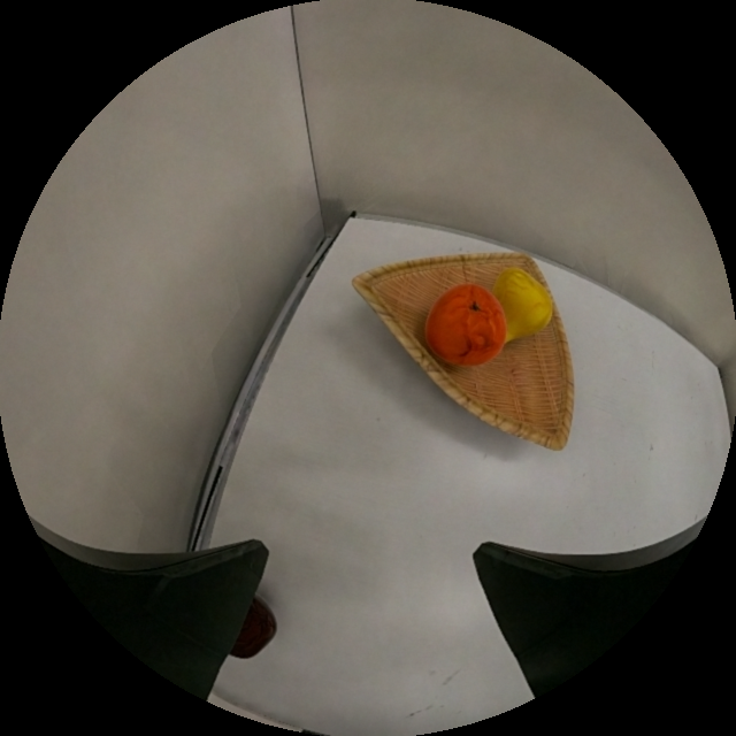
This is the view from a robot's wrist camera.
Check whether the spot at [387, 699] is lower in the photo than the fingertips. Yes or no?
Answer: yes
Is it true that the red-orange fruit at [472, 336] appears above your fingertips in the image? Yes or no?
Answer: yes
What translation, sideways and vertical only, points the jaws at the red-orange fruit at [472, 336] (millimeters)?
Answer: right 70, then up 68
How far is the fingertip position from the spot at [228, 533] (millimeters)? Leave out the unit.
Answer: 183
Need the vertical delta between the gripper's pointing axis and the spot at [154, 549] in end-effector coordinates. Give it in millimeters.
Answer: down 126
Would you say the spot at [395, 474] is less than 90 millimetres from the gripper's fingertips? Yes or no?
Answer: no
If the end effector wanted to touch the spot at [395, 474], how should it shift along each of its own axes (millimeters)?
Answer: right 22, then down 51, then forward 109
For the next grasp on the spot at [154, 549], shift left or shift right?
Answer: left
